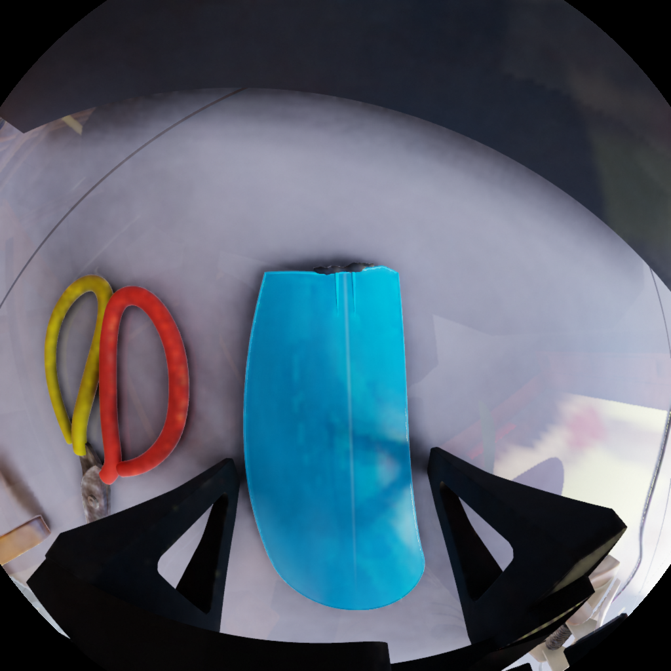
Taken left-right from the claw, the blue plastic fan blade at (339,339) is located 0.1 inches right.
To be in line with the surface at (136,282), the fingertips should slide 3.6 inches left.
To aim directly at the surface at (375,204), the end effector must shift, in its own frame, up.
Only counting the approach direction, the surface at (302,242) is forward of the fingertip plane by 1.2 inches.
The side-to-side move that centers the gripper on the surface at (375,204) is 0.7 inches right.
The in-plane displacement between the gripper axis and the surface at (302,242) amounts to 0.4 inches left and 3.4 inches up.
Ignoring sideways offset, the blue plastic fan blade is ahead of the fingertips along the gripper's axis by 0.3 inches.
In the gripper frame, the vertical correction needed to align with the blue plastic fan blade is 2.0 inches up.
